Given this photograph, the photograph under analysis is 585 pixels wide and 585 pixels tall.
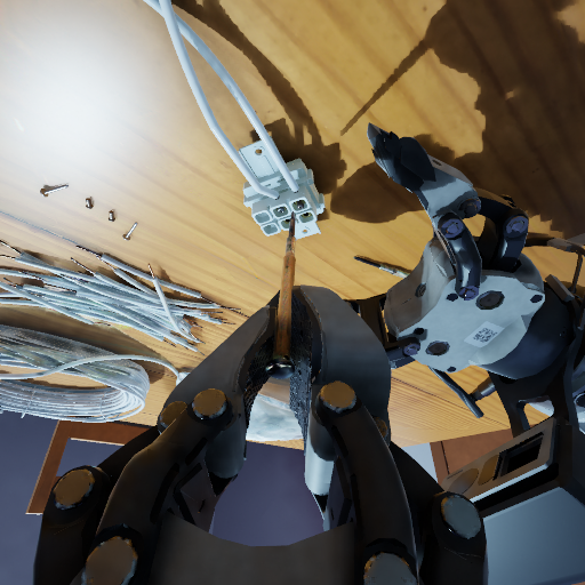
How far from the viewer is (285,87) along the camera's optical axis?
0.17m

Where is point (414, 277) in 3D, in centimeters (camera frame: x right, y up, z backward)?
(7.0, 0.9, -20.3)

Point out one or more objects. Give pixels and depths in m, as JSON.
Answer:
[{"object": "white cable coil", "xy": [71, 360], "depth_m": 0.362}, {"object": "white socket module", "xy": [261, 169], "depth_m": 0.201}, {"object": "screwdriver", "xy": [282, 346], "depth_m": 0.116}, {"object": "white wire", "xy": [207, 55], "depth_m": 0.150}]

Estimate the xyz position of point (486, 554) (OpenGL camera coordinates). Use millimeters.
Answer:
(38, -51, -69)

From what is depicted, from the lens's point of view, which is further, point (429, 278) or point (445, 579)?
point (429, 278)

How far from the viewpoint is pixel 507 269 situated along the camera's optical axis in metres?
0.17

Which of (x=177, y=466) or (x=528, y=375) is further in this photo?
(x=528, y=375)

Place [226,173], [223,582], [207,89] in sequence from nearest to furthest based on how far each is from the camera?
1. [223,582]
2. [207,89]
3. [226,173]

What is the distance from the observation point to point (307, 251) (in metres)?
0.28

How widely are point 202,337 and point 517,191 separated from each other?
0.32m

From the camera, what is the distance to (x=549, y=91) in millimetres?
176

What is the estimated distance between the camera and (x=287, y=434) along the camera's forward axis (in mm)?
441

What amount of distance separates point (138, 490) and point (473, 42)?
8.08 inches

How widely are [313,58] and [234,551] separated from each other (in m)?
0.18

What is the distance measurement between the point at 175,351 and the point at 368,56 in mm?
364

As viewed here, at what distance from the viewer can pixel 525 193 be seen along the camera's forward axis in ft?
0.75

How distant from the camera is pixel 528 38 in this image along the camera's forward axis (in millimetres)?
156

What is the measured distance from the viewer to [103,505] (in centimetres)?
7.4
